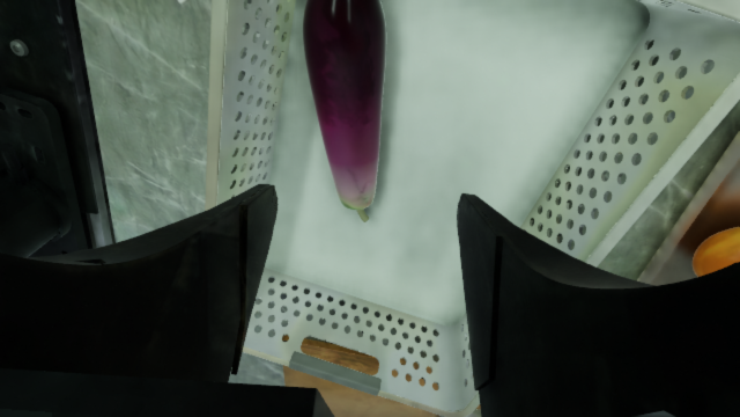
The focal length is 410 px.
Test item: indicate whether the purple eggplant at (349, 90) is located left or right of the gripper.
A) right
B) left
B)
Lateral offset, tool tip to the point at (352, 229), in cm?
left: 1.7 centimetres
After going 20 centimetres forward, am I still short of the purple eggplant at (349, 90)?
A) Yes
B) No
B)
